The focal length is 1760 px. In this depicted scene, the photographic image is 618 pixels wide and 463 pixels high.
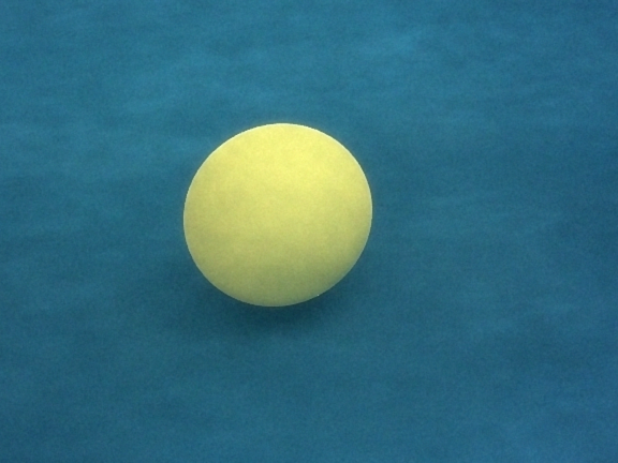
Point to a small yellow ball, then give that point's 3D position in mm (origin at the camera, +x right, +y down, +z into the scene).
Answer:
(267, 206), at (-10, -6, 443)

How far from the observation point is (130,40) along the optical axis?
61.6 centimetres

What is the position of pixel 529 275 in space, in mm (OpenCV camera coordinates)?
(60, 12, 479)

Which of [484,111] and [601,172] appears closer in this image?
[601,172]

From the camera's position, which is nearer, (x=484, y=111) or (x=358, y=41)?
(x=484, y=111)

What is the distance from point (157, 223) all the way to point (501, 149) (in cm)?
10.9

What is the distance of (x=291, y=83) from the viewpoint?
1.910 feet

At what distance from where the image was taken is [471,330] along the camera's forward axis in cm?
46.0

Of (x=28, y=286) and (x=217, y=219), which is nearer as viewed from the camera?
(x=217, y=219)

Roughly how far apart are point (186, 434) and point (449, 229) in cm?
11.2

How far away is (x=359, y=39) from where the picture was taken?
60.7 centimetres

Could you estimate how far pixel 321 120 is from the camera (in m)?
0.560

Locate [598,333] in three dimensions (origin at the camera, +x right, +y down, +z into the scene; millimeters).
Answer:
(75, 27, 455)

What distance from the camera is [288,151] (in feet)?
1.474

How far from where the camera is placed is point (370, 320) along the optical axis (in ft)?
1.528

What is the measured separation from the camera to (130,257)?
498mm

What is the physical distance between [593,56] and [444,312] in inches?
6.15

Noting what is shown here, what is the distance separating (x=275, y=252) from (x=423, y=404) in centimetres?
5.4
